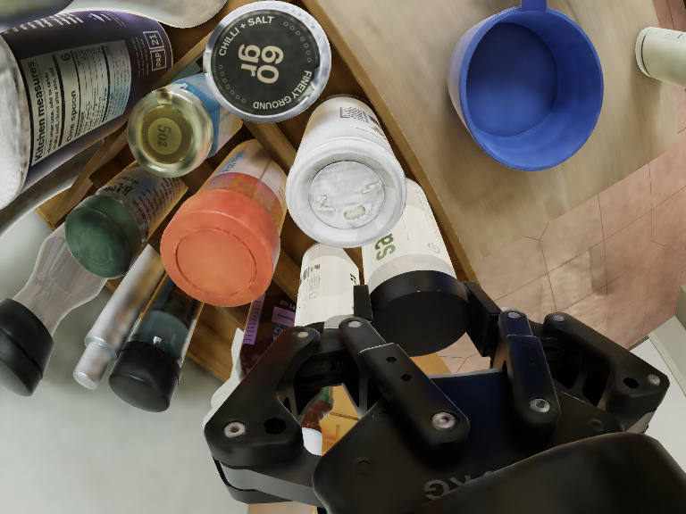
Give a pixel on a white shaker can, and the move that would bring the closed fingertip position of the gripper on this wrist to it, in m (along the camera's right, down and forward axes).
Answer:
(334, 203), offset (-0.039, -0.043, -0.031)

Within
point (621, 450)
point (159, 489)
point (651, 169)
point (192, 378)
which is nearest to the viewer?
point (621, 450)

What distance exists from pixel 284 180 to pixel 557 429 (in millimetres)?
183

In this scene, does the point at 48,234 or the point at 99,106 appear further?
the point at 48,234

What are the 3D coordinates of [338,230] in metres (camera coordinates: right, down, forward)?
(-0.002, -0.011, 0.147)

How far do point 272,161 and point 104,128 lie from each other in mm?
102

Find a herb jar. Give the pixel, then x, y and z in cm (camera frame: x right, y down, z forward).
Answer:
(98, 243), at (-13.0, -0.7, 15.1)

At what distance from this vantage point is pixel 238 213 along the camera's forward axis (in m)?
0.138

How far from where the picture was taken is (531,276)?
1.523 meters

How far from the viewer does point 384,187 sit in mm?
135

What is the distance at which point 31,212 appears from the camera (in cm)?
20.6

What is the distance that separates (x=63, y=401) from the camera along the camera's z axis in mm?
174

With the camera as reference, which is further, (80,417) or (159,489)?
(159,489)

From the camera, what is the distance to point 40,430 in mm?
146

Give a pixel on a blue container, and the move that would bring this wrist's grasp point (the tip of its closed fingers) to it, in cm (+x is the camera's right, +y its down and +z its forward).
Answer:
(517, 95), offset (9.3, -14.0, 4.2)

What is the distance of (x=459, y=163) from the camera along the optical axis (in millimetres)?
248

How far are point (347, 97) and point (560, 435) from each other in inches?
8.23

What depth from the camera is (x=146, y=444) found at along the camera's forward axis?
21.7 cm

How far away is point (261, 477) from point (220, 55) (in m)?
0.150

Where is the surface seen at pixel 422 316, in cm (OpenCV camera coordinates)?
(3.5, 2.6, 14.8)
